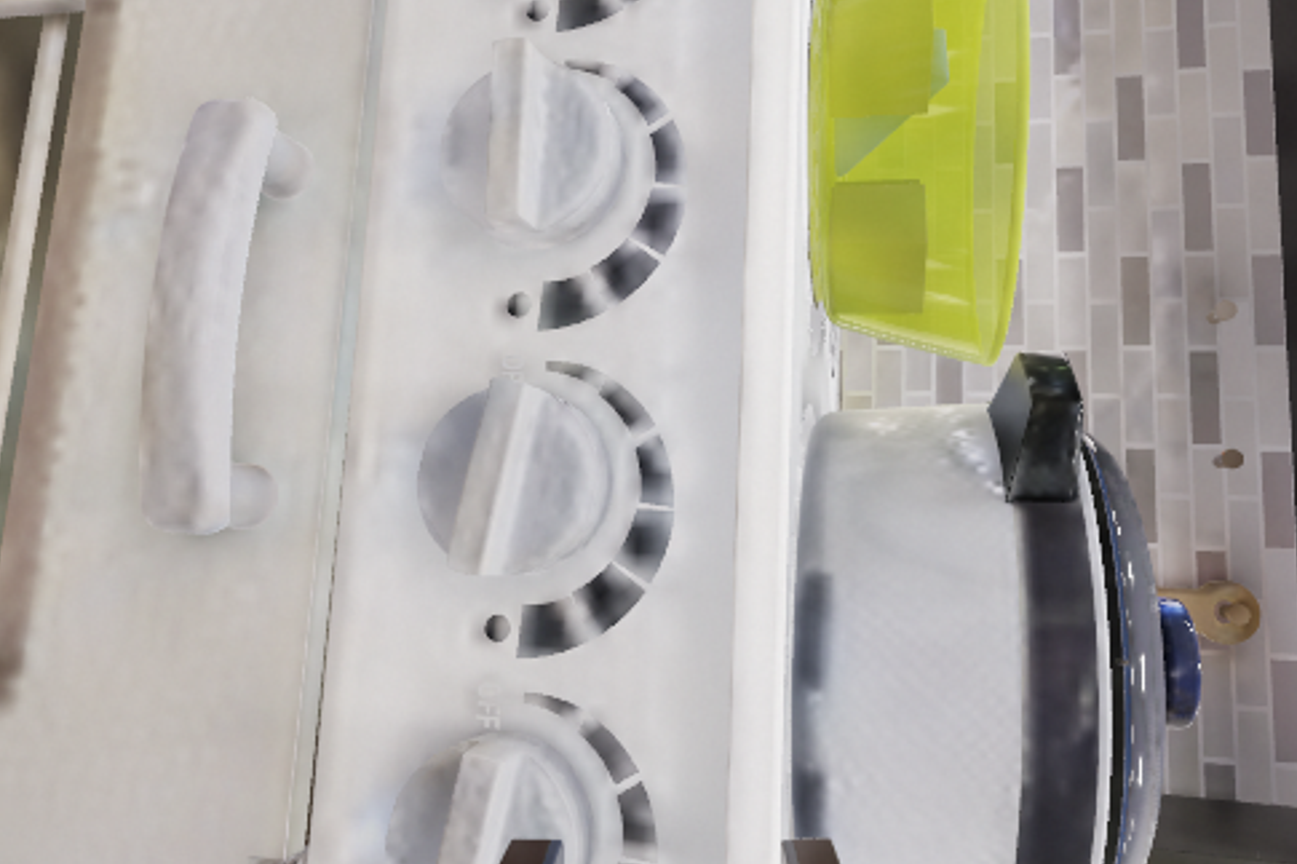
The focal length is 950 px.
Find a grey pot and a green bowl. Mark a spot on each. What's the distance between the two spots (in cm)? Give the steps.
Grey pot: pixel (923, 555), depth ≈ 19.3 cm
Green bowl: pixel (881, 28), depth ≈ 21.8 cm
Difference across the image ≈ 11.6 cm
Depth difference = 21.8 - 19.3 = 2.5 cm
Total distance = √(difference across the image² + depth difference²) = √(11.6² + 2.5²) = 11.9 cm
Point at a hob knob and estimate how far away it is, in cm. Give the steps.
Position in the image: (477, 496)
Edges: (417, 476), (614, 476)
Size in the image = 614 - 417 = 197 px
Real size ≈ 4.1 cm
Depth = focal length · real size / size in the image = 950 · 4.1 / 197 = 19.8 cm
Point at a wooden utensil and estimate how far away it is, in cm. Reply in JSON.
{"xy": [1196, 608], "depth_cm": 41.4}
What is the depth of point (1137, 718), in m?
0.182
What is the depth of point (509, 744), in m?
0.188
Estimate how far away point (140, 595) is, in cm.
22.3
